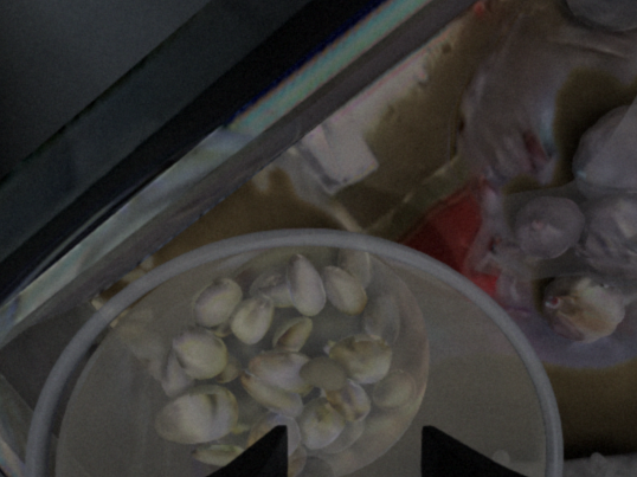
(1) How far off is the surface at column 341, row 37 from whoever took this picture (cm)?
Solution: Maybe 14.2 centimetres.
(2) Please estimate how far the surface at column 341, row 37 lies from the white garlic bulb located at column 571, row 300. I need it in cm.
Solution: I get 18.6 centimetres.
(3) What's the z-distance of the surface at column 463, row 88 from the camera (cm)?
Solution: Estimated at 23.7 centimetres.
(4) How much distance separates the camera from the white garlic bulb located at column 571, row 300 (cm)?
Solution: Maybe 21.8 centimetres.
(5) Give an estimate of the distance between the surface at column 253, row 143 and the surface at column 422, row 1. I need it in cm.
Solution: Best guess: 7.9 centimetres.
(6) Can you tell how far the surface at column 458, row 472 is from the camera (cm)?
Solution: 7.7 centimetres or so.
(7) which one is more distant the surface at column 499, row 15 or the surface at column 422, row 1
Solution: Probably the surface at column 499, row 15.
